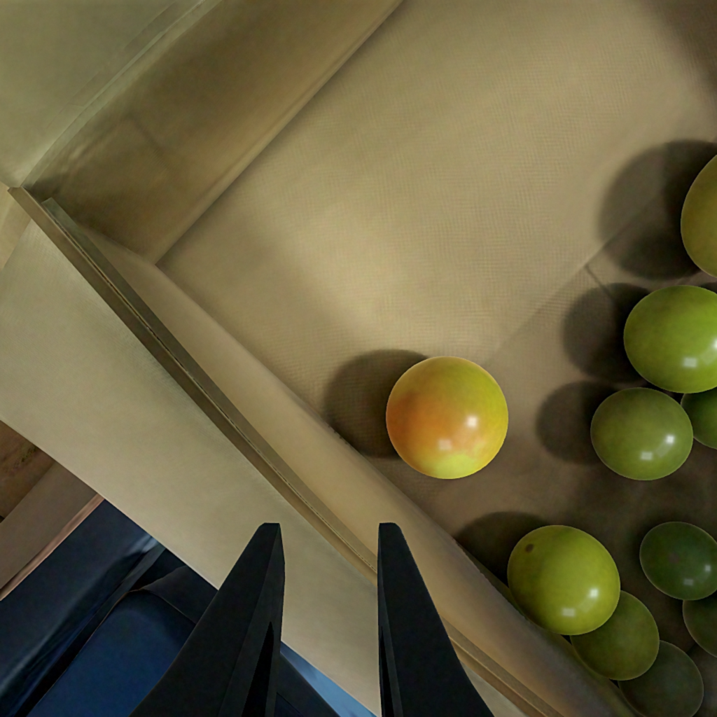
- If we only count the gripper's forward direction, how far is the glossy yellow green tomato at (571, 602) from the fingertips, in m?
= 0.060
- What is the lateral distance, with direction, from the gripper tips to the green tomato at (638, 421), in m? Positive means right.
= 0.116
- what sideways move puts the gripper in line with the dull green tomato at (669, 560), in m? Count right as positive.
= 0.137
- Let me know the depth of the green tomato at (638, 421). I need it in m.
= 0.222
